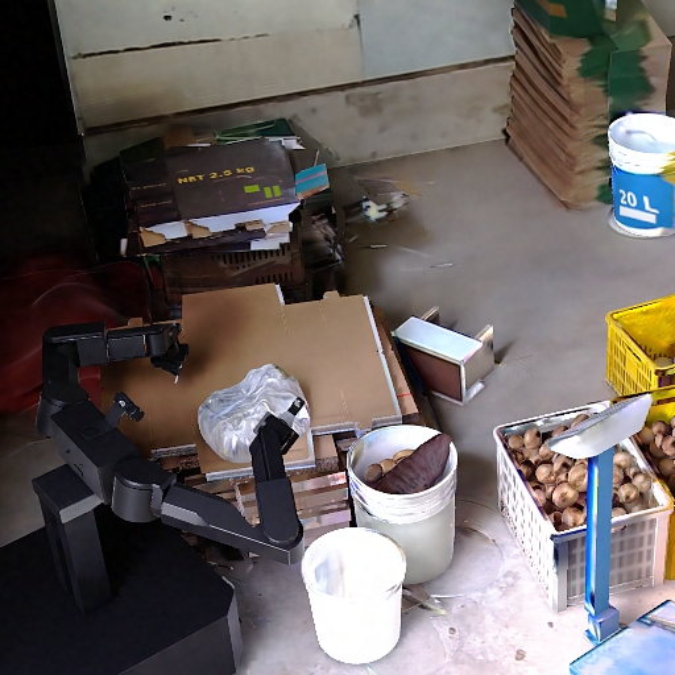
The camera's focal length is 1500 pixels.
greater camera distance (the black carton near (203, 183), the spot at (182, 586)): The black carton near (203, 183).
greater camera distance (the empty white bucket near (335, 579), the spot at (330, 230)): The spot at (330, 230).
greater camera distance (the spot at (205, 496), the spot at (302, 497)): The spot at (302, 497).
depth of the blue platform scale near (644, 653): 3.75 meters.
